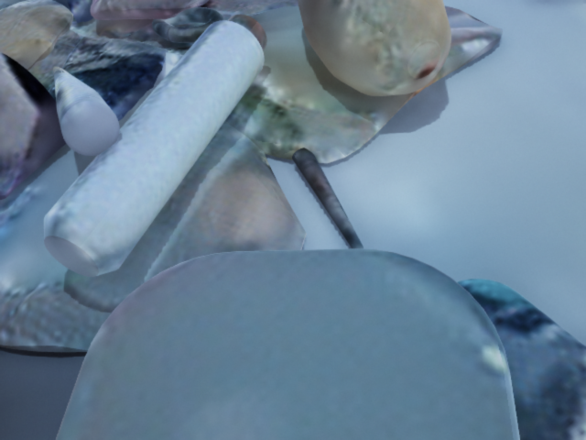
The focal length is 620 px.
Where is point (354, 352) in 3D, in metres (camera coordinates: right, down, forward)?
(0.010, 0.022, 0.104)

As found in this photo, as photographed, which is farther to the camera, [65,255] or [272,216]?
[272,216]

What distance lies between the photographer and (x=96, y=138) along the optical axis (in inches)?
6.59

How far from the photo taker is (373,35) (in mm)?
188

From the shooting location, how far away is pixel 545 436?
0.375 feet

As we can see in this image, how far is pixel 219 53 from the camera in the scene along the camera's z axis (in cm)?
19.5

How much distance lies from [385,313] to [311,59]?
140mm

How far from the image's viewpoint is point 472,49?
224mm

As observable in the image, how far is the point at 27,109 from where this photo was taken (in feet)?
0.64

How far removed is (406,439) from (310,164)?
113mm

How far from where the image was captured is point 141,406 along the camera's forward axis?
0.10 meters

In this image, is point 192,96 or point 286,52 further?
point 286,52

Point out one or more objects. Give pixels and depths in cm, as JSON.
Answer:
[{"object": "white tube", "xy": [152, 151], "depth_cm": 17.0}, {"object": "thin pale tube", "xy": [61, 82], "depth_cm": 20.0}, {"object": "dark slender utensil", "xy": [312, 176], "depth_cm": 19.1}]

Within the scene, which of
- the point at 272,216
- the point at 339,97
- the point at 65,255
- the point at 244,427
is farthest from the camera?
the point at 339,97

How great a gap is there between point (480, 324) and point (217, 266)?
50mm

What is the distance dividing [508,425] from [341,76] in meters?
0.14

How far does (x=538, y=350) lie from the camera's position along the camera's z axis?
126 millimetres

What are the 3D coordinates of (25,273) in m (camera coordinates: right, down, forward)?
(-0.077, 0.015, 0.179)
